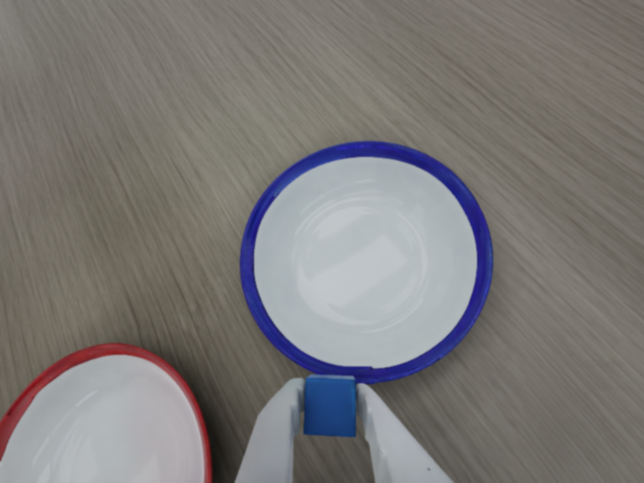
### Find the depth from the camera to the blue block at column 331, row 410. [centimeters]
11.8

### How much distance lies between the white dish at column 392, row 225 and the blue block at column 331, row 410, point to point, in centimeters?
12.3

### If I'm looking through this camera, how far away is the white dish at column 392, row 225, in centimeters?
20.5

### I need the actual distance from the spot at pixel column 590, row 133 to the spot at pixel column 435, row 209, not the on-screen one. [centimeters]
12.4

